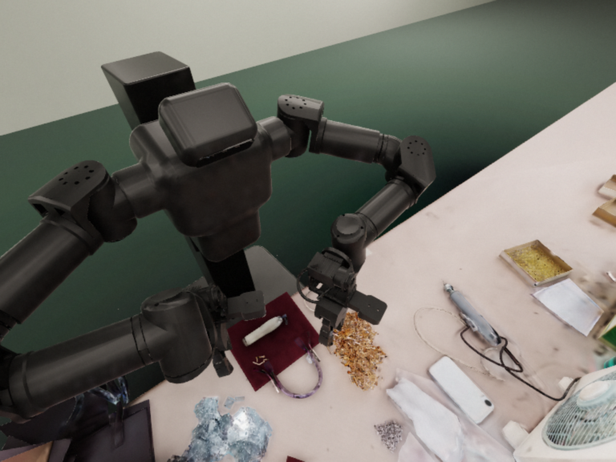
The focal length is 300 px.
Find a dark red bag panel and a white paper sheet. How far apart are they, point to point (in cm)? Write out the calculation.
Dark red bag panel: pixel (301, 338), depth: about 84.4 cm
White paper sheet: pixel (579, 318), depth: about 85.6 cm
Difference across the image: about 79.8 cm
Depth difference = 85.6 - 84.4 = 1.2 cm
Distance = sqrt(difference across the image^2 + depth difference^2) = sqrt(79.8^2 + 1.2^2) = 79.8 cm
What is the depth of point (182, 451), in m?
0.68
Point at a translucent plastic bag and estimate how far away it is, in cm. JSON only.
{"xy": [486, 451], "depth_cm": 64.0}
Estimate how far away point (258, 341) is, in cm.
84.2
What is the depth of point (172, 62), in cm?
70.2
